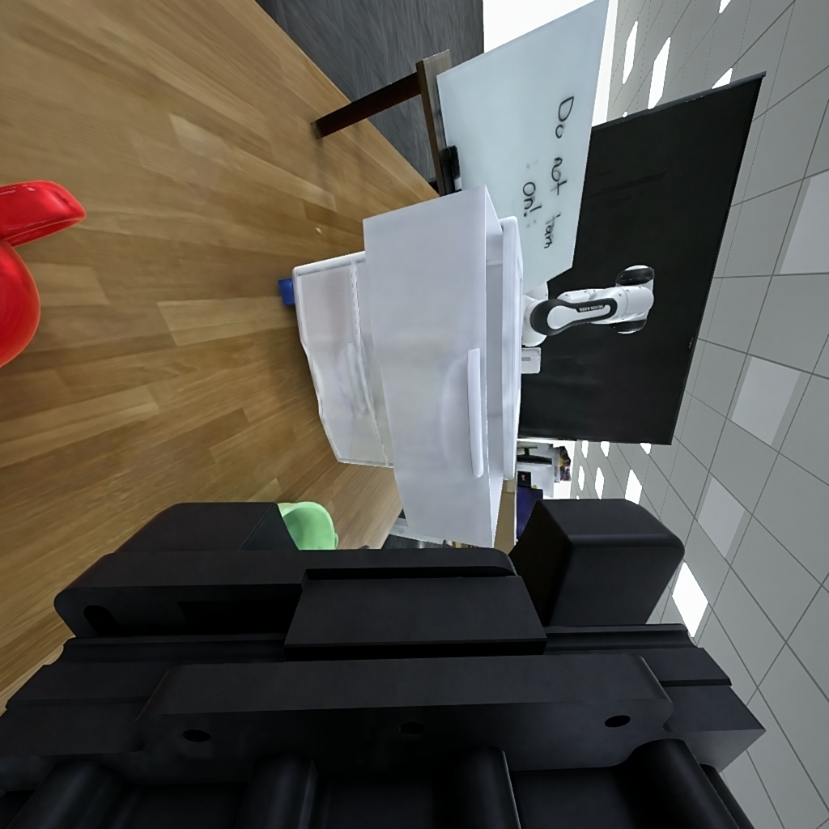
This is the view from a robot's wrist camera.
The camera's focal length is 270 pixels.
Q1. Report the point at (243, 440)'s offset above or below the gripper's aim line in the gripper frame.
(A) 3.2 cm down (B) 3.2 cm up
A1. (A)

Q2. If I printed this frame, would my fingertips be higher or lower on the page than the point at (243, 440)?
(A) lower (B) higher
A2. (A)

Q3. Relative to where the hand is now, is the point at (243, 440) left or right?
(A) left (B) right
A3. (A)

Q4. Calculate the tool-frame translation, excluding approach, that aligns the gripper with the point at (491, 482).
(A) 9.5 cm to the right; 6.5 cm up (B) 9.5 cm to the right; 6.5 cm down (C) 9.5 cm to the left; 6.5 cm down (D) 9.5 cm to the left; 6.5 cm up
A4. (B)

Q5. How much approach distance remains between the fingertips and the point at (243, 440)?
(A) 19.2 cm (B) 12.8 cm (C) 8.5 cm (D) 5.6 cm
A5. (A)

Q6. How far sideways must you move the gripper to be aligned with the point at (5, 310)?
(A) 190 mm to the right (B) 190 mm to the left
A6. (B)

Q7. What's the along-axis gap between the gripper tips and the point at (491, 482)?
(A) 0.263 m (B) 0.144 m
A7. (B)

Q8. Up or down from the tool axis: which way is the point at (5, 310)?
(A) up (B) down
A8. (A)

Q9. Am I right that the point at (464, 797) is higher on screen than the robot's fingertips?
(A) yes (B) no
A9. (B)

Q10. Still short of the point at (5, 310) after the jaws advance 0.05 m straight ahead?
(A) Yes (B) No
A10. (B)

